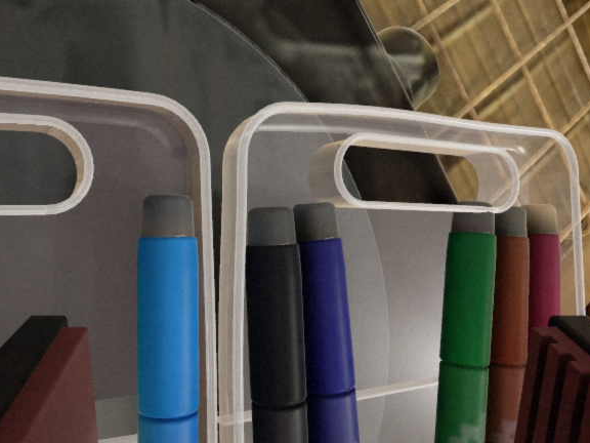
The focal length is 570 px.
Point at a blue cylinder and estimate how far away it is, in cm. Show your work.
Location: (167, 369)
Endpoints: (167, 194), (167, 418)
Size in pixels = 418 − 194 = 224 px
Actual size ≈ 4.1 cm
Distance from the camera = focal length × actual size / size in pixels = 570 × 4.1 / 224 = 10.4 cm
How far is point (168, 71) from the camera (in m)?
0.12
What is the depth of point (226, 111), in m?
0.13
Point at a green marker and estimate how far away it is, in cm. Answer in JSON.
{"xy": [459, 405], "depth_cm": 13.8}
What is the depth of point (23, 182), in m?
0.11
